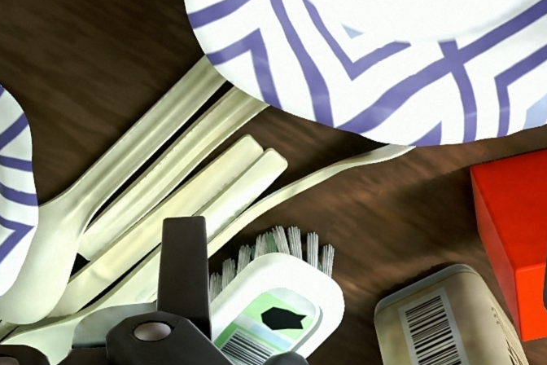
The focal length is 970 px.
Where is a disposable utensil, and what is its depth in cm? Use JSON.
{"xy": [140, 193], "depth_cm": 32.7}
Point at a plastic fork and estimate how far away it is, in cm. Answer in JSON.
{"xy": [322, 174], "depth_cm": 31.9}
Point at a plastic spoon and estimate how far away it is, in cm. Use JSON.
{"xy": [43, 270], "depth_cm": 33.1}
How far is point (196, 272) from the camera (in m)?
0.144
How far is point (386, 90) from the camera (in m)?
0.266
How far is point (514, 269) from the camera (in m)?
0.283
